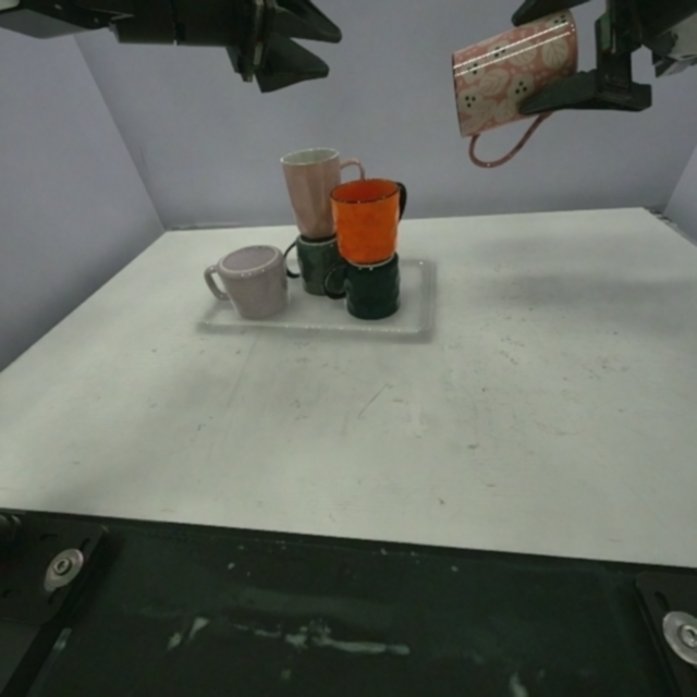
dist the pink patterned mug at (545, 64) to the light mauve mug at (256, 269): 40.7 centimetres
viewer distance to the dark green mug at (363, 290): 50.6 centimetres
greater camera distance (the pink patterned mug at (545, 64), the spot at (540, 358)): the spot at (540, 358)
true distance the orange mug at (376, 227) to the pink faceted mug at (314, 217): 12.5 centimetres
